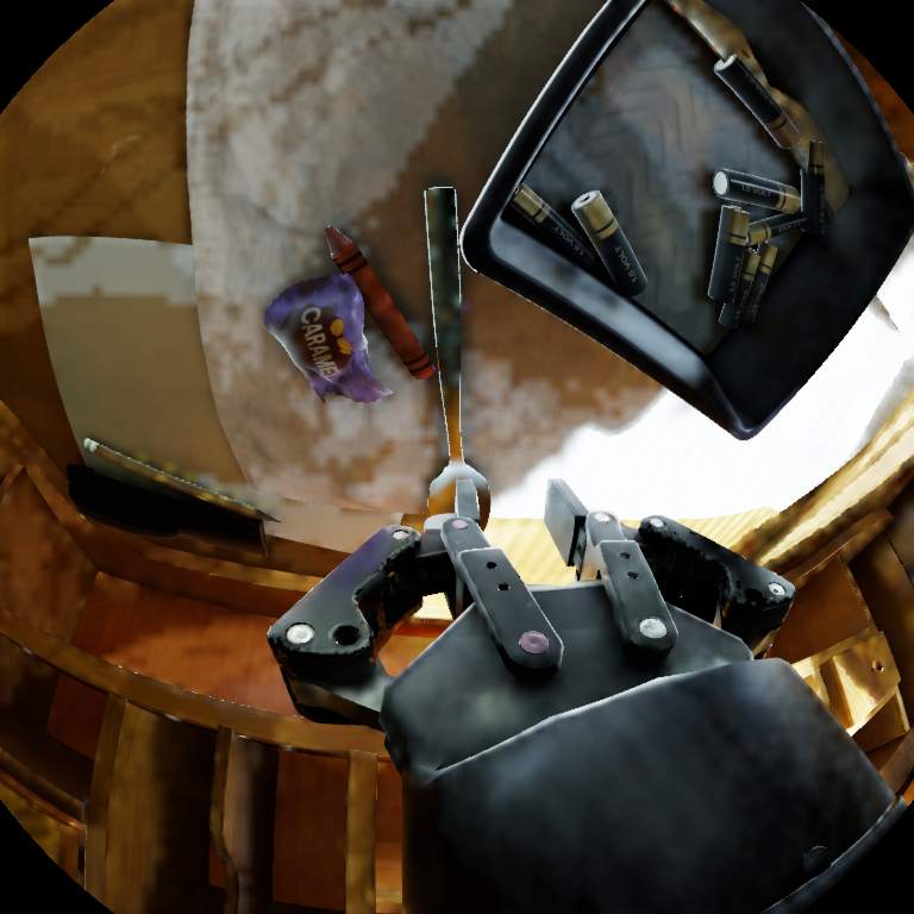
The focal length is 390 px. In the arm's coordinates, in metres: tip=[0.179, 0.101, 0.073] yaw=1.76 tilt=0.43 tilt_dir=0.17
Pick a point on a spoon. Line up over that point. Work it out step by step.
Spoon: at (444, 220)
Going straight down, the gripper lands at: (494, 415)
Offset right in the picture ≈ -0.028 m
Offset up in the picture ≈ 0.103 m
Picture right, in the arm's axes = (cos(yaw), sin(yaw)) = (cos(1.76), sin(1.76)) = (-0.188, 0.982)
Picture up, in the arm's axes = (-sin(yaw), cos(yaw)) = (-0.982, -0.188)
Move = offset right · picture right + offset up · picture up = -0.028 · (-0.188, 0.982) + 0.103 · (-0.982, -0.188) = (-0.096, -0.047) m
Target = tip + move = (0.179, 0.101) + (-0.096, -0.047) = (0.083, 0.054) m
Length of the move = √((-0.096)² + (-0.047)²) = 0.107 m
Lined up before the move (within 0.02 m)? 0.107 ≥ 0.02, so no
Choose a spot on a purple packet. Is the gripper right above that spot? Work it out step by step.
Purple packet: at (317, 314)
Going straight down, the gripper lands at: (494, 415)
Offset right in the picture ≈ -0.083 m
Offset up in the picture ≈ 0.067 m
Picture right, in the arm's axes = (cos(yaw), sin(yaw)) = (cos(1.76), sin(1.76)) = (-0.188, 0.982)
Picture up, in the arm's axes = (-sin(yaw), cos(yaw)) = (-0.982, -0.188)
Move = offset right · picture right + offset up · picture up = -0.083 · (-0.188, 0.982) + 0.067 · (-0.982, -0.188) = (-0.050, -0.094) m
Target = tip + move = (0.179, 0.101) + (-0.050, -0.094) = (0.129, 0.007) m
Length of the move = √((-0.050)² + (-0.094)²) = 0.106 m
Lined up (within 0.02 m)? 0.106 ≥ 0.02, so no
